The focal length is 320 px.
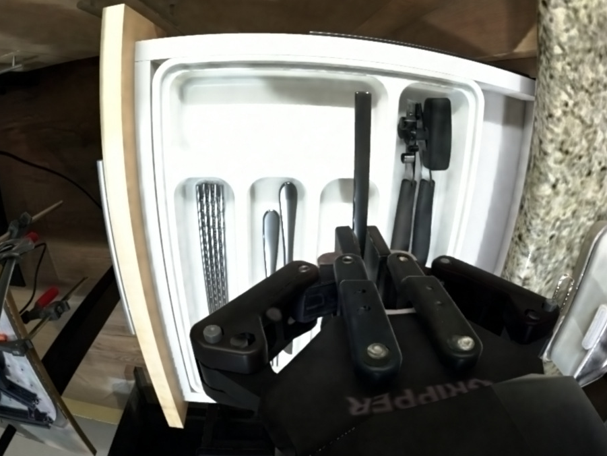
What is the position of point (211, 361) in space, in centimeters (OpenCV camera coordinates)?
(-2.5, 3.8, 8.2)

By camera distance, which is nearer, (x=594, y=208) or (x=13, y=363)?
(x=594, y=208)

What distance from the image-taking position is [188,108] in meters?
0.273

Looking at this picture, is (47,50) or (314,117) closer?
(314,117)

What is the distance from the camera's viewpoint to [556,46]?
184mm

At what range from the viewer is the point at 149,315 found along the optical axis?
27.4cm

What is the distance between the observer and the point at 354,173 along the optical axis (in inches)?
6.13

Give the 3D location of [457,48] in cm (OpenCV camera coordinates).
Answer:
(22.4, -25.6, 37.5)

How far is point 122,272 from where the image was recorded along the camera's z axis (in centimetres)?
25.4

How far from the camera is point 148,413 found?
1.317 m

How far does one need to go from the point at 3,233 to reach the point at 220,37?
4.309 feet

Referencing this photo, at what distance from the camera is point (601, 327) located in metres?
0.209

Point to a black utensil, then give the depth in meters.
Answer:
(436,125), 0.262 meters

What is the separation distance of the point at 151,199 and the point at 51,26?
0.511 metres

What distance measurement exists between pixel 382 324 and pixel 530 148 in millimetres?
264

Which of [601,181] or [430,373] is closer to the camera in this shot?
[430,373]

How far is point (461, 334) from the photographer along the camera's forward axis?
7.7 cm

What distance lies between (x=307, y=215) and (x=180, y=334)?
18.9 cm
